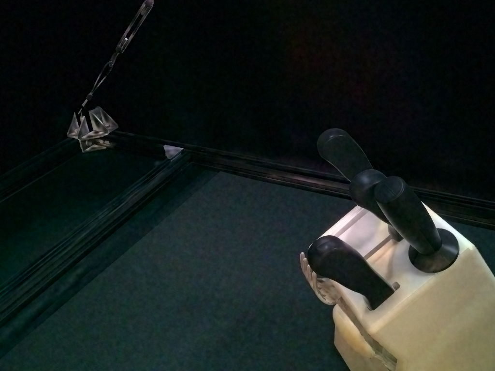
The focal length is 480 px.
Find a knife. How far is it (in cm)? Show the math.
Position in the image: (335, 258)
Edges: (342, 284), (361, 255)
Apparent size = sqrt((361 - 342)**2 + (284 - 255)**2) = 35 px
Actual size ~ 1.6 cm
Distance = focal length * actual size / apparent size = 480 * 1.6 / 35 = 21.9 cm
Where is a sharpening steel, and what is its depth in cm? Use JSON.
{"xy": [405, 219], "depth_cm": 20.2}
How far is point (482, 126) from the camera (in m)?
0.42
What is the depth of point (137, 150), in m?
0.62
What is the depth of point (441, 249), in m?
0.22
